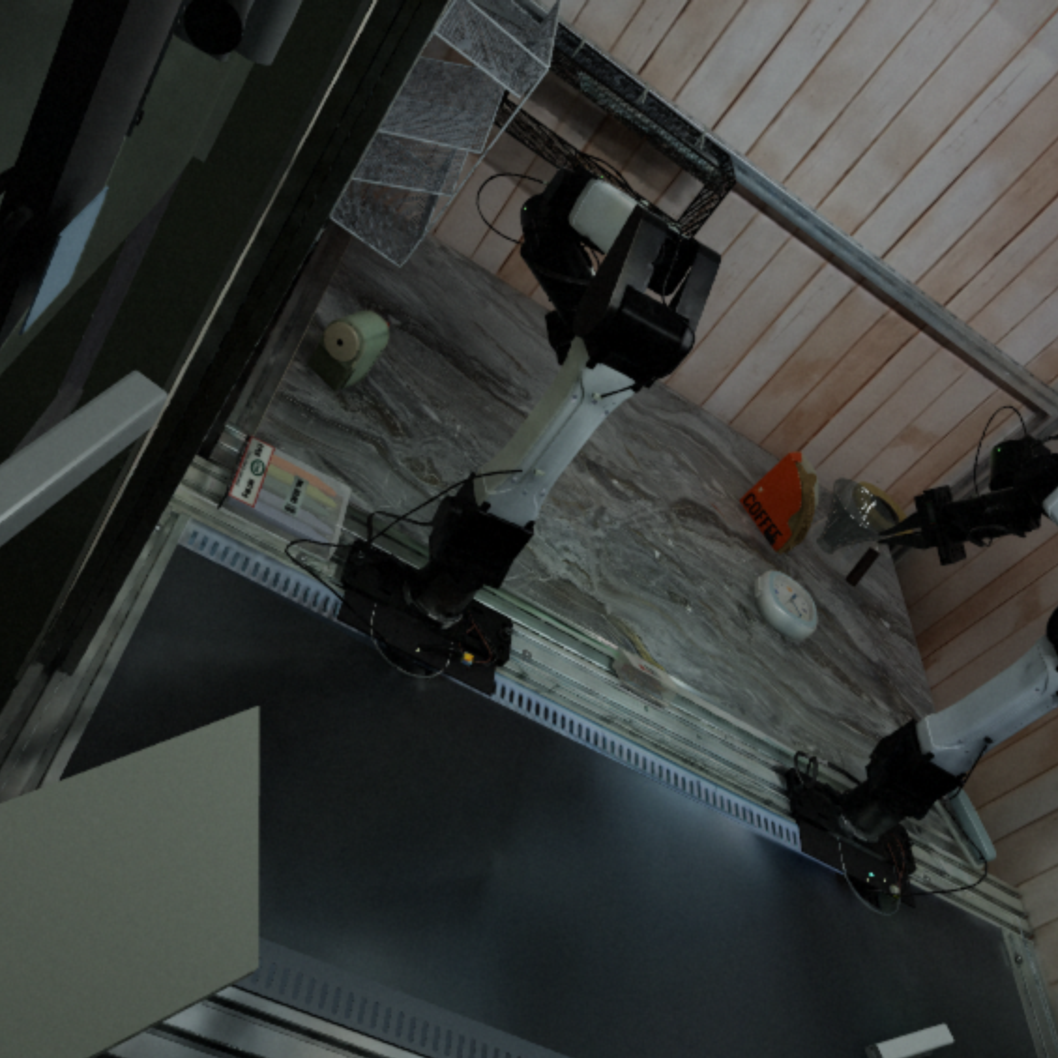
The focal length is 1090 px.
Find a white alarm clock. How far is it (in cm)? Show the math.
Position in the image: (774, 590)
Edge pixels: (758, 578), (812, 632)
Size in pixels = √((812 − 758)² + (632 − 578)²) = 76 px
Real size ≈ 10.8 cm
Distance = focal length × real size / size in pixels = 1090 × 10.8 / 76 = 154.9 cm
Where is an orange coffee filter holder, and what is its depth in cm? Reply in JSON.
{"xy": [774, 527], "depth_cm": 171.0}
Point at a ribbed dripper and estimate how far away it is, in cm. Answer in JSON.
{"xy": [869, 517], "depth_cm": 155.4}
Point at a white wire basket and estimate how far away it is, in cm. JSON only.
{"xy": [542, 36], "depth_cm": 135.6}
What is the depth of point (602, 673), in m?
1.27
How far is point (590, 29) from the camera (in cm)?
154.2
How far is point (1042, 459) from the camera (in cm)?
132.3
